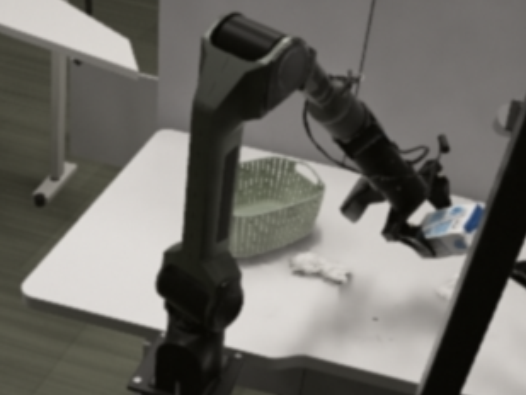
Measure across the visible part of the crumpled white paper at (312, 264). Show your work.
Actual size ≈ 9.8 cm
Endpoints: (289, 257), (347, 275)
Apparent size = √((347 − 289)² + (275 − 257)²) = 61 px
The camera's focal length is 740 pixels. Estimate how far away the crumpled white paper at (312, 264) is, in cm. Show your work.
Depth = focal length × actual size ÷ apparent size = 740 × 9.8 ÷ 61 = 118.9 cm
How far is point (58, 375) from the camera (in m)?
1.961
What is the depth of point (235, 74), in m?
0.724
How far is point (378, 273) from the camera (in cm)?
124.4
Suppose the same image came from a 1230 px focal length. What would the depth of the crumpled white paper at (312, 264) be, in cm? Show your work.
Depth = focal length × actual size ÷ apparent size = 1230 × 9.8 ÷ 61 = 197.6 cm
